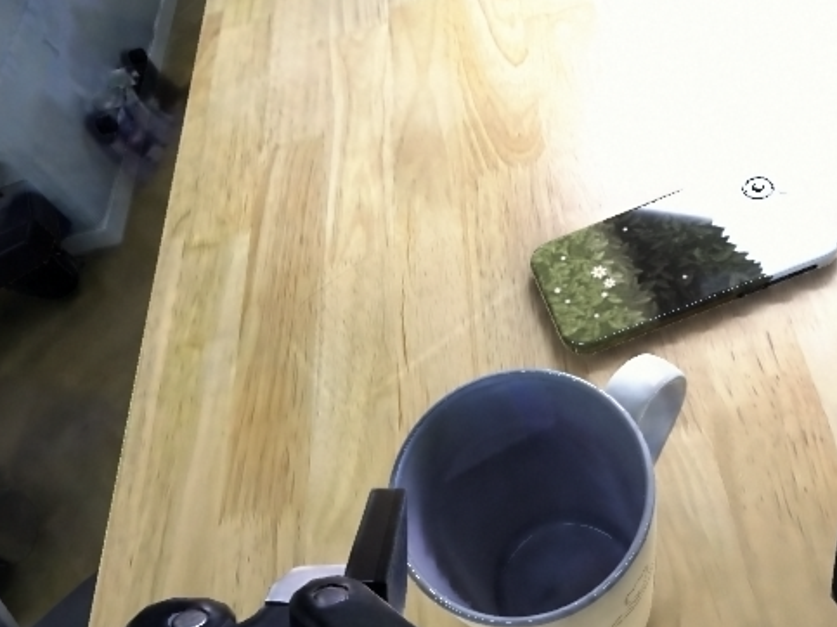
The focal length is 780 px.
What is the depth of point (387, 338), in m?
0.446
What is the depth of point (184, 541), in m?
0.413
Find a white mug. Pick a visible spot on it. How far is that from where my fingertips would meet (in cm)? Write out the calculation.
Where the fingertips would meet: at (609, 510), depth ≈ 16.7 cm
White mug: at (562, 577), depth ≈ 33.8 cm
Forward = object depth − fingertip depth = 33.8 − 16.7 = 17.1 cm
Right of the fingertips ≈ 1.5 cm
Down from the fingertips ≈ 6.7 cm
Total distance = √(forward² + right² + down²) = √(17.1² + 1.5² + 6.7²) = 18.4 cm
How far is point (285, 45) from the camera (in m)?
0.629
